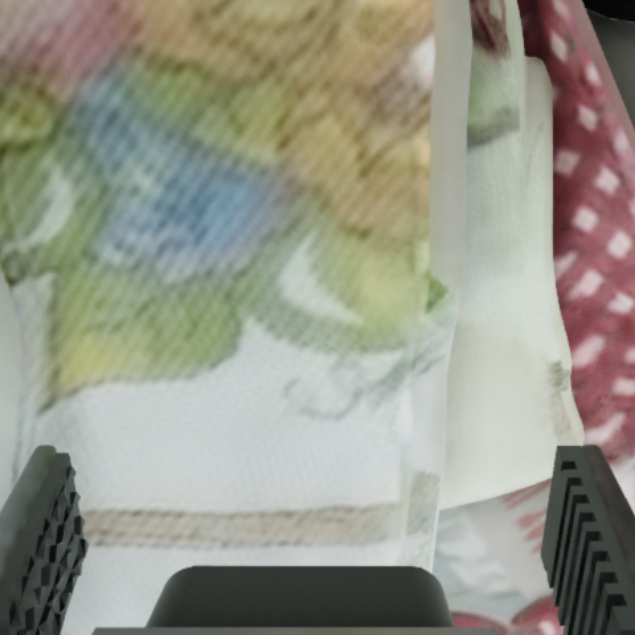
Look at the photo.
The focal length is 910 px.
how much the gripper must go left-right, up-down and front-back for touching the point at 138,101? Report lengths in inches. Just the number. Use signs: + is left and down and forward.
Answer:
[+1.1, -2.5, +0.8]
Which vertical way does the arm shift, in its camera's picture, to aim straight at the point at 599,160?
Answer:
up
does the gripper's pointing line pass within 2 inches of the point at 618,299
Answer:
no
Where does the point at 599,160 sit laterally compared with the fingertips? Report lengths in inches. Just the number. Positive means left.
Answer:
-2.2
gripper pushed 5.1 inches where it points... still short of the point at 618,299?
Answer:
no
